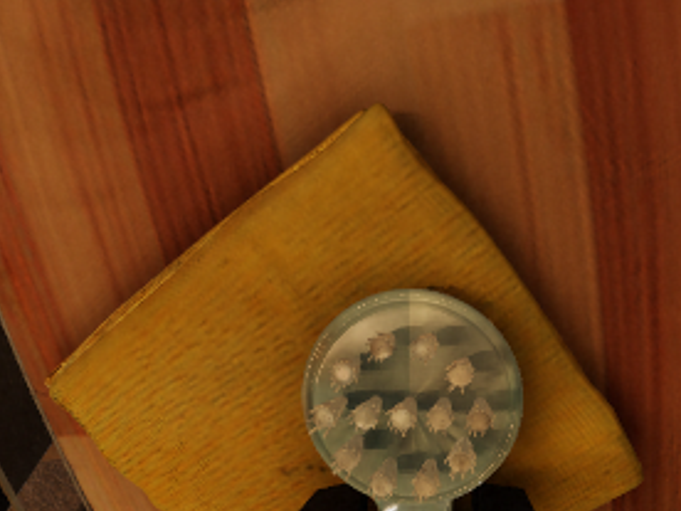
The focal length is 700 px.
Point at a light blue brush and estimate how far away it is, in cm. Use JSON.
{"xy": [428, 440], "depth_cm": 12.6}
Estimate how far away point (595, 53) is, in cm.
12.7
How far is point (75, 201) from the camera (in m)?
0.135
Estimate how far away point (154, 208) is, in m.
0.136
